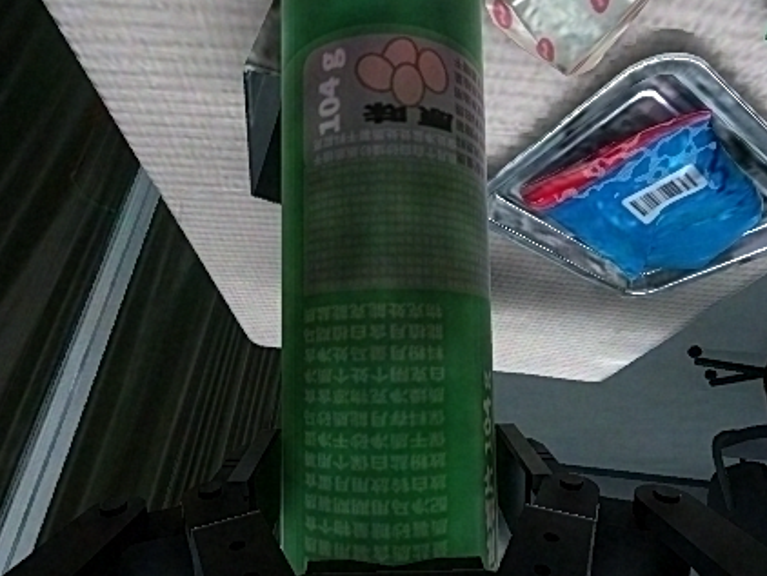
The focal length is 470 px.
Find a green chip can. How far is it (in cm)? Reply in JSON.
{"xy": [357, 235], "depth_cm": 11.5}
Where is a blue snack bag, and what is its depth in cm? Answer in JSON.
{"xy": [697, 202], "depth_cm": 34.7}
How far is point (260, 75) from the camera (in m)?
0.256
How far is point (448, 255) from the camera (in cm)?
11.8
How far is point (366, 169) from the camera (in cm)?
11.6
